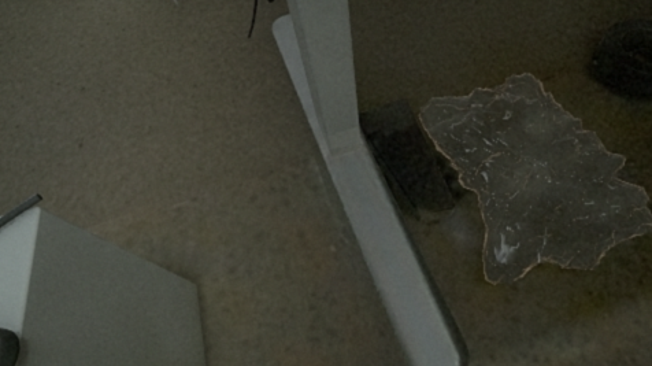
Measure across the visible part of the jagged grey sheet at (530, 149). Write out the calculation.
Real size: about 27.6 cm
Edge pixels: (503, 83), (579, 268)
Size in pixels = sqrt((579 - 503)^2 + (268 - 83)^2) = 200 px
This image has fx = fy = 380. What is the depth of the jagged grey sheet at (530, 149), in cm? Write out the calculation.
Distance from the camera = focal length * real size / size in pixels = 380 * 27.6 / 200 = 52.4 cm
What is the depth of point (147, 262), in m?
0.43
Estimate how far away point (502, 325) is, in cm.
48.1
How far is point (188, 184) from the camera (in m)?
0.64
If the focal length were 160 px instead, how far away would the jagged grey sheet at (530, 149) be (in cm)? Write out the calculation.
Distance from the camera = focal length * real size / size in pixels = 160 * 27.6 / 200 = 22.1 cm
